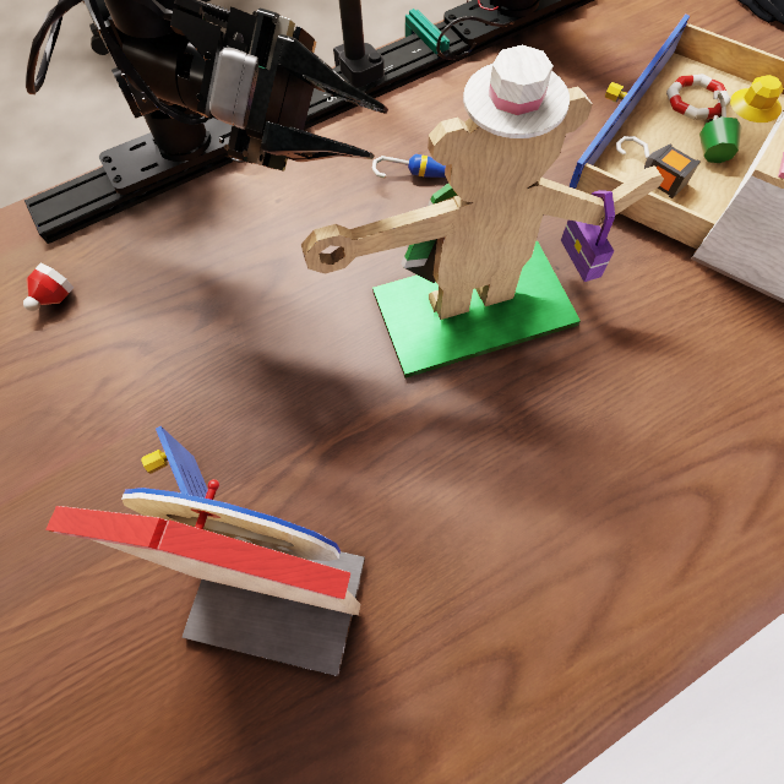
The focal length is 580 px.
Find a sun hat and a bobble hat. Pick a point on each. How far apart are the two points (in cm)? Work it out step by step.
Sun hat: at (526, 98), depth ≈ 37.9 cm
Bobble hat: at (56, 288), depth ≈ 63.6 cm
Offset across the image ≈ 46.2 cm
Depth offset = 63.6 - 37.9 = 25.7 cm
Straight-line distance = √(offset across the image² + depth offset²) = √(46.2² + 25.7²) = 52.9 cm
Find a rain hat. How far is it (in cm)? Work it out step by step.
Location: (761, 94)
Edges: (750, 87), (772, 120)
Span in pixels = √((772 - 750)² + (120 - 87)²) = 40 px
True span ≈ 5.1 cm
Depth = focal length · true span / span in pixels = 580 · 5.1 / 40 = 74.0 cm
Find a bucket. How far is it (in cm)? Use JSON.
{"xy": [716, 146], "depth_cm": 68.5}
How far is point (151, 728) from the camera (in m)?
0.486
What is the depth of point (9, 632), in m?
0.519
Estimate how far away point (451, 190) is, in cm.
48.6
